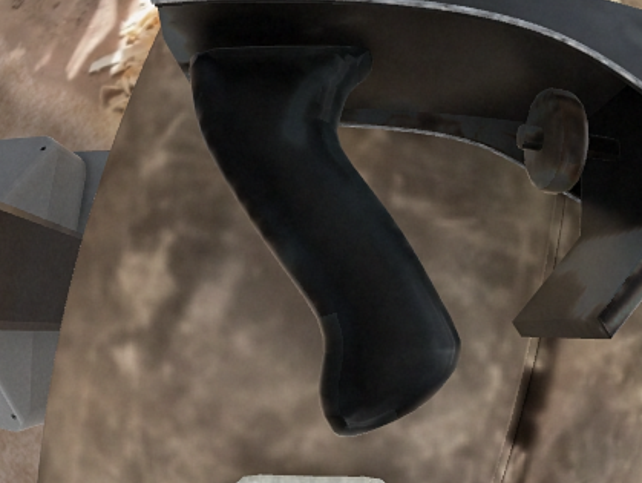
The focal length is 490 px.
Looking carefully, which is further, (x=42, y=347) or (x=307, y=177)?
(x=42, y=347)

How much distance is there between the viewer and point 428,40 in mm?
101

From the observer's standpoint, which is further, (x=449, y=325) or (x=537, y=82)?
(x=537, y=82)

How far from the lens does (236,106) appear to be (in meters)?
0.10

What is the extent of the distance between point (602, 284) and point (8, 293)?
0.48 metres

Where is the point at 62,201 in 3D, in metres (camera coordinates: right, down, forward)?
(-0.429, -0.077, 0.730)

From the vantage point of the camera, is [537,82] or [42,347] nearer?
[537,82]

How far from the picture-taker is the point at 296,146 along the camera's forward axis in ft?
0.31

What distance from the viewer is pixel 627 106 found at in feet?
0.34

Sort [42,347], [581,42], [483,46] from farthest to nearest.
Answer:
[42,347] > [483,46] > [581,42]

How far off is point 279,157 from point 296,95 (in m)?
0.01

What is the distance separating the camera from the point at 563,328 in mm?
93

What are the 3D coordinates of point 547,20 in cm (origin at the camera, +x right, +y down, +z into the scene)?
(4.2, -4.3, 8.0)

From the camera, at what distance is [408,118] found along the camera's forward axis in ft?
0.45

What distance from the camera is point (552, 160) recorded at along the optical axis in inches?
3.91

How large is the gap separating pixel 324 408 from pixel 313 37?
0.08 m

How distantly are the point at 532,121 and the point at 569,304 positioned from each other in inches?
1.83

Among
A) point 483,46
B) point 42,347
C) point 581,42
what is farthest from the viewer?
point 42,347

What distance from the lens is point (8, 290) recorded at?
1.324ft

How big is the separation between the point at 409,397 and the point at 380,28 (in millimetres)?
77

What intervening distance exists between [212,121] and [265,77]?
0.01 metres

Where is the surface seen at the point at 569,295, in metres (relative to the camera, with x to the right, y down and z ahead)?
(0.055, 0.011, 0.098)

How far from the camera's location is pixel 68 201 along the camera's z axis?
2.461 ft
